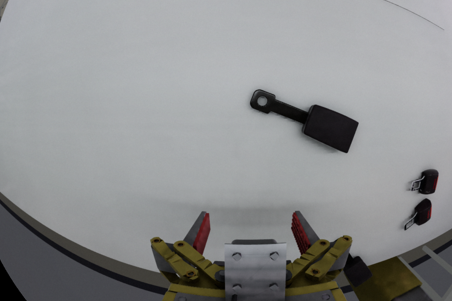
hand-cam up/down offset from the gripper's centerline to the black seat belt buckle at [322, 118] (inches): 4.1 up
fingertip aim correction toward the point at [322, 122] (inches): 3.9 right, 3.9 up
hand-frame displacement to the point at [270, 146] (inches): 1.2 right, 2.5 up, 3.6 forward
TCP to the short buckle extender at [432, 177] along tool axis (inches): 2.5
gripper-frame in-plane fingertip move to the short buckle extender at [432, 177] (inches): 15.0 right, 0.4 down
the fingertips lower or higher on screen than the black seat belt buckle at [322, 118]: lower
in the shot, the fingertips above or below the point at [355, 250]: above
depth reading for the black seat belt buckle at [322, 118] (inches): 9.8
